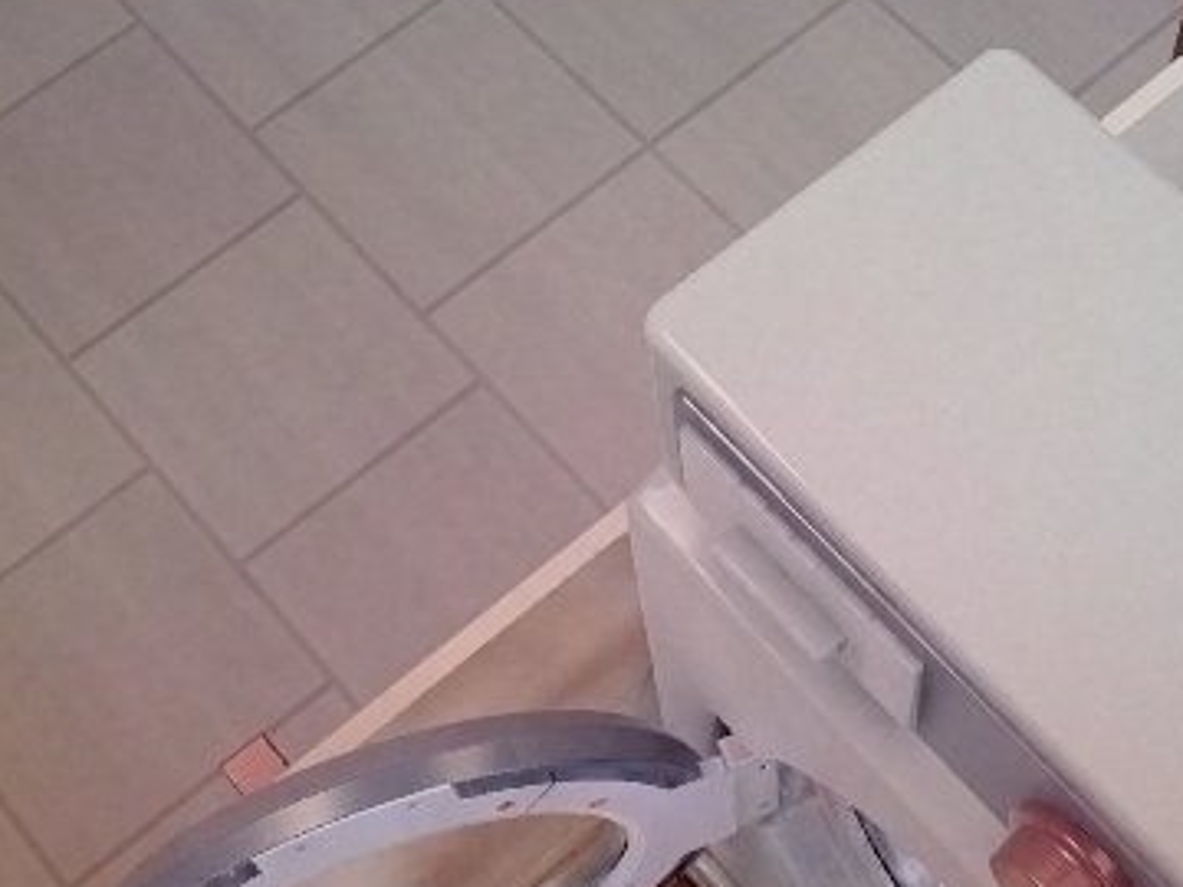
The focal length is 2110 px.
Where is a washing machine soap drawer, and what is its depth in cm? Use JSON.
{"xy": [800, 599], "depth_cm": 60.6}
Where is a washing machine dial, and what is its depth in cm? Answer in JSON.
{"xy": [1069, 882], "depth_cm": 55.2}
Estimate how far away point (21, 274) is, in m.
2.207
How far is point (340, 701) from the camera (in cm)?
198.6
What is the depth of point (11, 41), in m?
2.336
